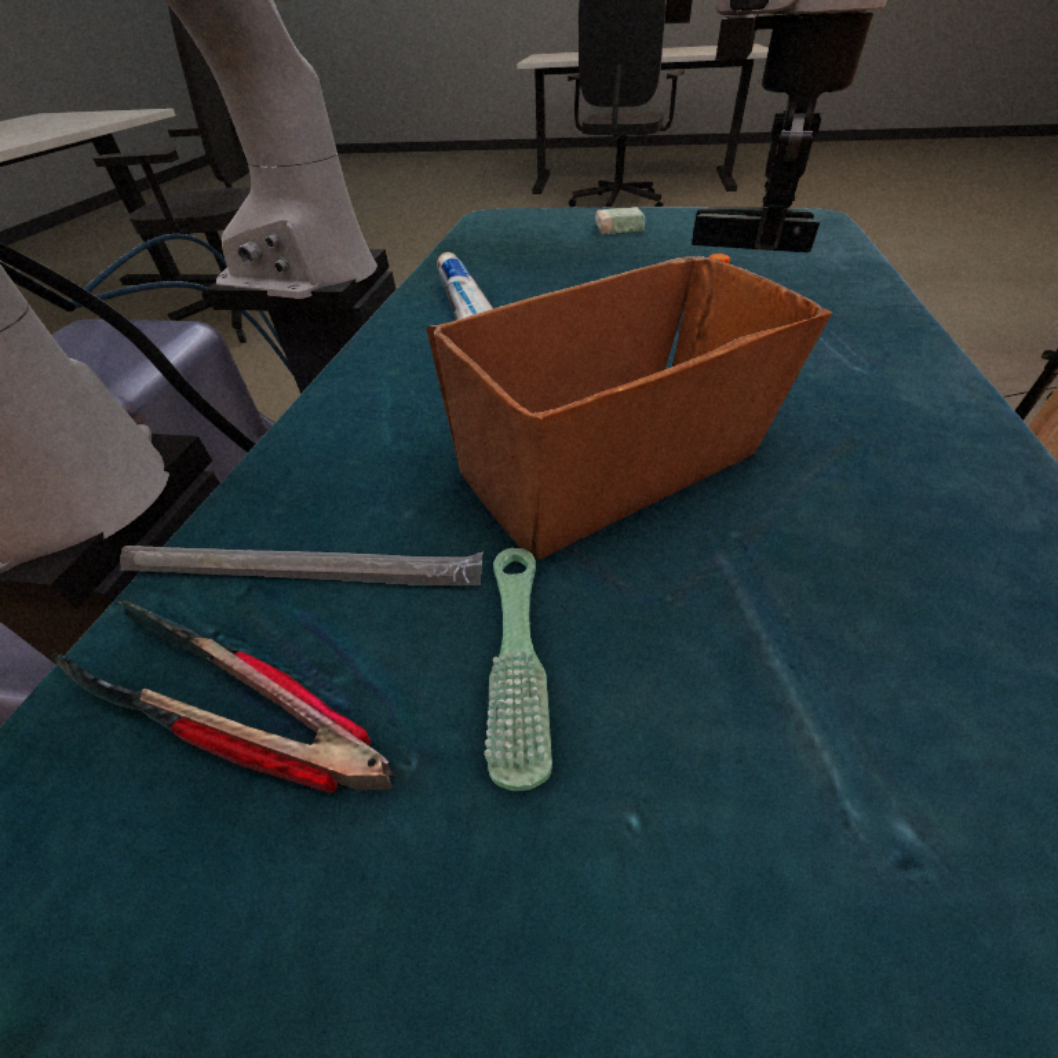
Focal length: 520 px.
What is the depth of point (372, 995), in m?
0.217
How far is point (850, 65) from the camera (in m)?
0.433
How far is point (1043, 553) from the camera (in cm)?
36.6
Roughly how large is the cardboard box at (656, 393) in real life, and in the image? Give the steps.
Actual size ~ 27.0 cm
Edges: (454, 451), (811, 350)
Size in pixels = sqrt((811 - 454)**2 + (451 - 350)**2) = 371 px
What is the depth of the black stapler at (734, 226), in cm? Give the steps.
Actual size ~ 6.4 cm
Edges: (694, 224), (758, 228)
Size in pixels = sqrt((758 - 694)**2 + (228 - 224)**2) = 64 px
Depth = focal length * actual size / size in pixels = 520 * 6.4 / 64 = 52.0 cm
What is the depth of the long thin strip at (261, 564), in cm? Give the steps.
Actual size ~ 27.0 cm
Edges: (120, 562), (481, 569)
Size in pixels = sqrt((481 - 120)**2 + (569 - 562)**2) = 361 px
Depth = focal length * actual size / size in pixels = 520 * 27.0 / 361 = 38.9 cm
